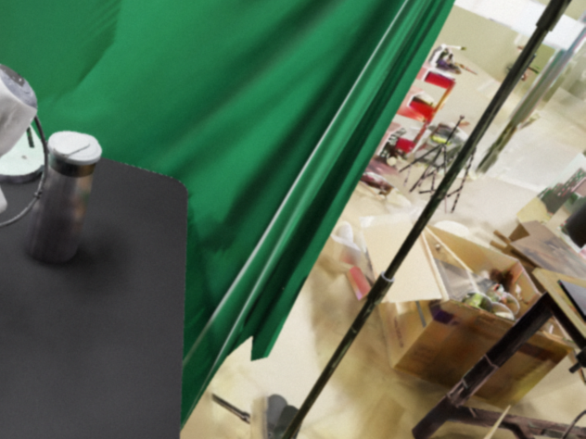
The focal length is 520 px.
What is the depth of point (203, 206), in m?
1.343
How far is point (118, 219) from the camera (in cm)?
112.5
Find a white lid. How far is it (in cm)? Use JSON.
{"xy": [57, 144], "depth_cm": 84.5}
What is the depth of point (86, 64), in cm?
132.3
